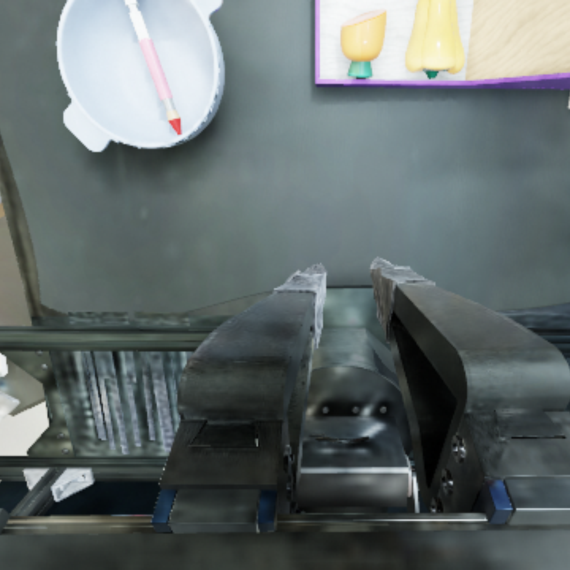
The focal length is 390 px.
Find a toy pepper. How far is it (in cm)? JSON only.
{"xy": [445, 45], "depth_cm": 31.2}
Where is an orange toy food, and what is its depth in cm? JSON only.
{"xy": [366, 32], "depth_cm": 29.9}
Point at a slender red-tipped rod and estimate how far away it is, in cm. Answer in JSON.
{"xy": [163, 84], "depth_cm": 31.6}
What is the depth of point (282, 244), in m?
0.39
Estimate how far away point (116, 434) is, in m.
0.46
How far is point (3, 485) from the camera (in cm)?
49.5
